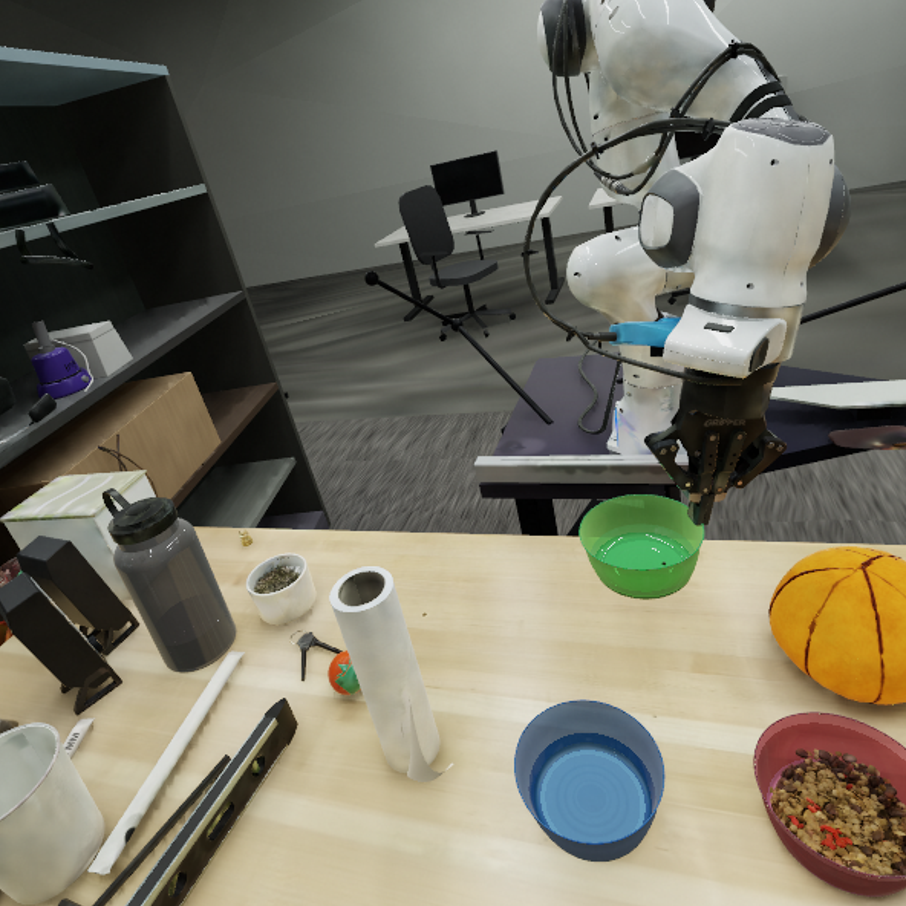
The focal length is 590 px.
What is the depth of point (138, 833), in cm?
55.6
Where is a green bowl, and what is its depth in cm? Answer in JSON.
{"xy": [629, 534], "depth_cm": 65.2}
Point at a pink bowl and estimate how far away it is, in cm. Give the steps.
Position in the image: (871, 750)
Opposite edges: (792, 855), (902, 745)
Size in the image = sqrt((902 - 792)**2 + (855 - 745)**2) = 156 px
Real size ~ 12.0 cm
Depth = focal length * real size / size in the image = 590 * 12.0 / 156 = 45.4 cm
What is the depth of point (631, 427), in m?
1.016
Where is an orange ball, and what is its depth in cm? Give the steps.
Position in the image: (886, 628)
Opposite edges: (828, 688), (903, 560)
Size in the image = sqrt((903 - 828)**2 + (688 - 560)**2) = 148 px
Real size ~ 13.1 cm
Depth = focal length * real size / size in the image = 590 * 13.1 / 148 = 52.2 cm
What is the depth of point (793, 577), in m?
0.554
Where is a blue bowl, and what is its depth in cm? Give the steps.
Position in the image: (597, 785)
Opposite edges: (540, 827), (642, 724)
Size in the image = sqrt((642 - 540)**2 + (827 - 724)**2) = 145 px
Real size ~ 11.8 cm
Depth = focal length * real size / size in the image = 590 * 11.8 / 145 = 48.0 cm
